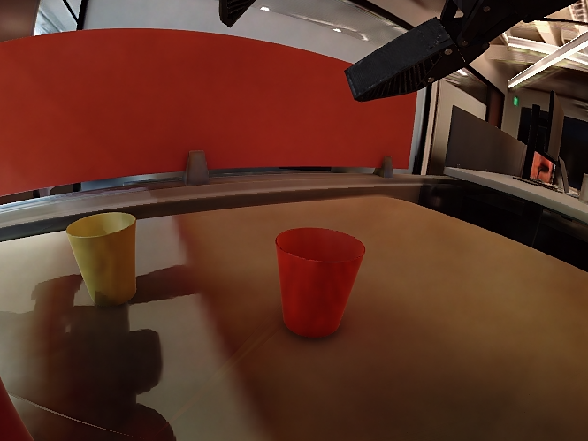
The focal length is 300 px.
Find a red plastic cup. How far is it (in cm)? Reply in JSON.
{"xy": [321, 298], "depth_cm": 22.8}
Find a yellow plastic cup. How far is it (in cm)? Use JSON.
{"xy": [116, 256], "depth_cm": 23.4}
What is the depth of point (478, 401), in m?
0.181
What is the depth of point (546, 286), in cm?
37.5
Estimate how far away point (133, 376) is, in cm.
18.0
